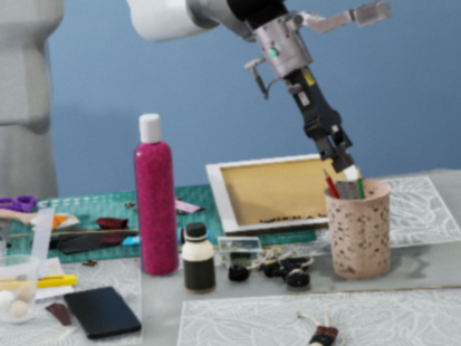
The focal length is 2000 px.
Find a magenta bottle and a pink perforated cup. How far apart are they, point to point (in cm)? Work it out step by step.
Magenta bottle: pixel (149, 186), depth: about 279.1 cm
Pink perforated cup: pixel (371, 221), depth: about 274.8 cm
Difference in the image plane: about 31.1 cm
Depth difference = 279.1 - 274.8 = 4.3 cm
Straight-line distance = sqrt(difference in the image plane^2 + depth difference^2) = sqrt(31.1^2 + 4.3^2) = 31.4 cm
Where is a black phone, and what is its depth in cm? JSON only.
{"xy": [109, 305], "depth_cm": 271.4}
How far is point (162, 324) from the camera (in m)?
2.670
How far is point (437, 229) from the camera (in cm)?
295.3
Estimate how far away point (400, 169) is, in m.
3.790
